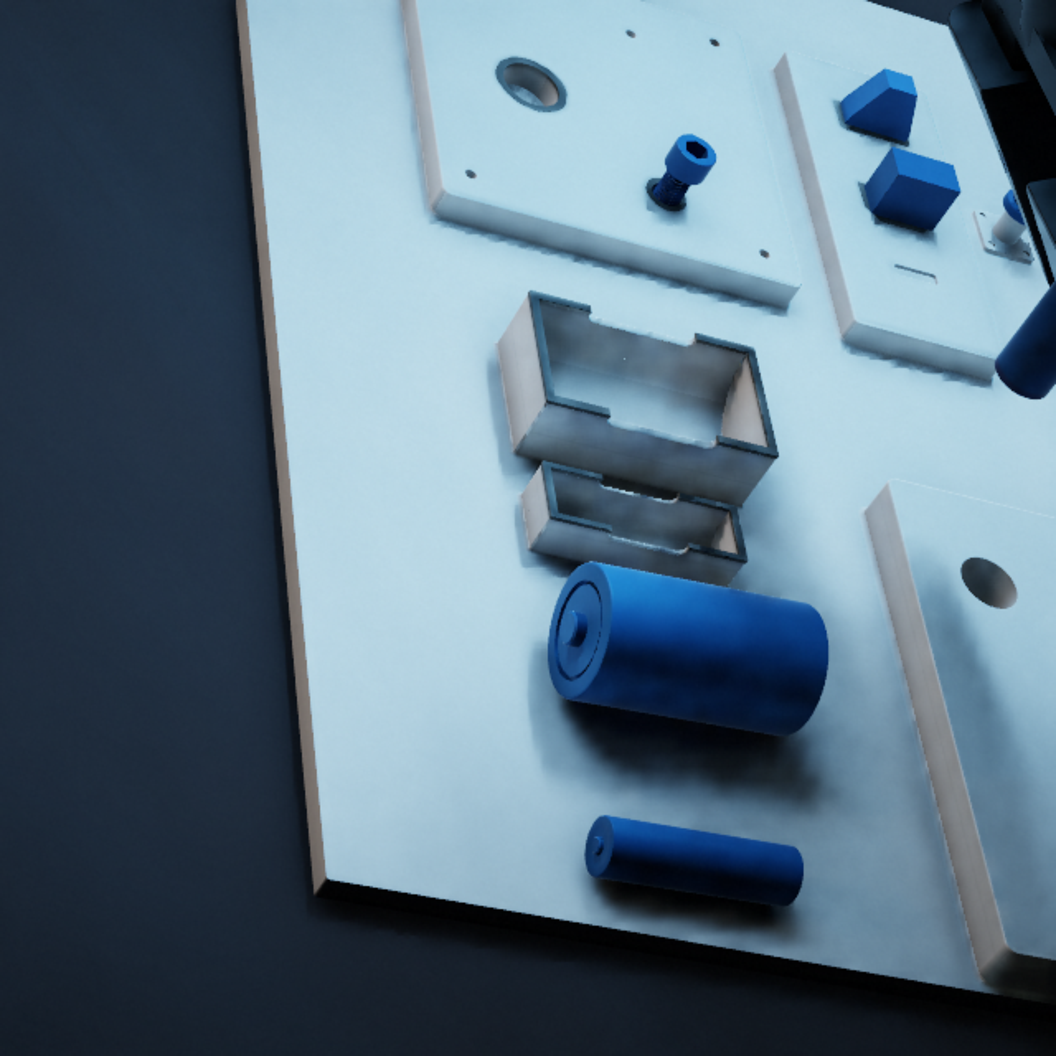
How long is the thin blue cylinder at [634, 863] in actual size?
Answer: approx. 5.2 cm
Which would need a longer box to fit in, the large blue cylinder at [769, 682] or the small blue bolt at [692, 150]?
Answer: the large blue cylinder
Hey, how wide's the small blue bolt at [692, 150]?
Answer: approx. 1.2 cm
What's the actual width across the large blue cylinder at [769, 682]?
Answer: approx. 3.2 cm
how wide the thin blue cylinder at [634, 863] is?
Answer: approx. 1.4 cm
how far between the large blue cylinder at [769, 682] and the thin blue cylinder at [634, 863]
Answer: approx. 6.2 cm
